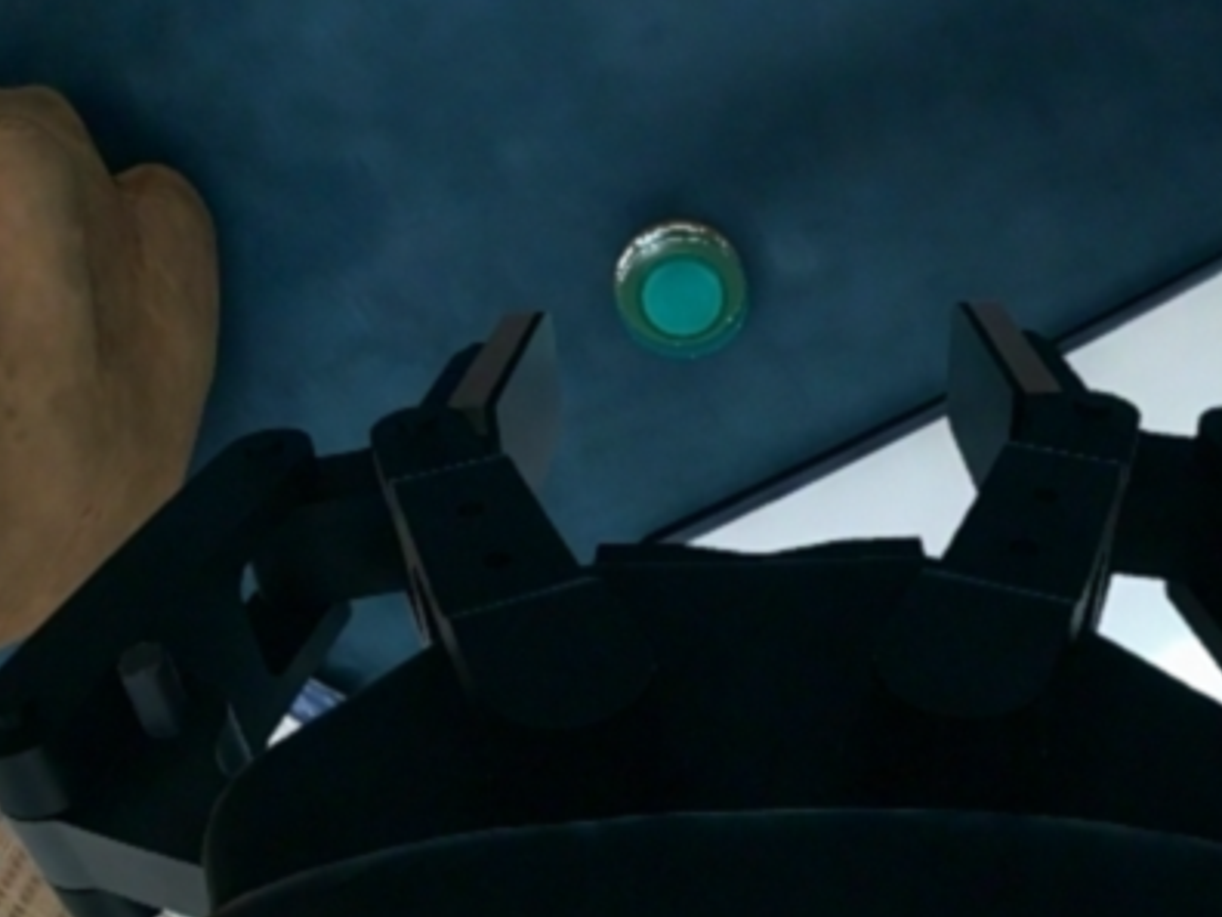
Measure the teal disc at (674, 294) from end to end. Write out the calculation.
Real size ≈ 3.0 cm
Endpoints: (617, 294), (749, 294)
Apparent size = 749 - 617 = 132 px
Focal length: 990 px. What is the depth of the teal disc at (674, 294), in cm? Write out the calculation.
Depth = focal length × real size / apparent size = 990 × 3.0 / 132 = 22.5 cm
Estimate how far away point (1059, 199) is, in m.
0.23
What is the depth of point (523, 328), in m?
0.14
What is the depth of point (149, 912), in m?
0.07
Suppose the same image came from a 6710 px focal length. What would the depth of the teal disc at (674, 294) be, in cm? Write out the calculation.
Depth = focal length × real size / apparent size = 6710 × 3.0 / 132 = 152.5 cm
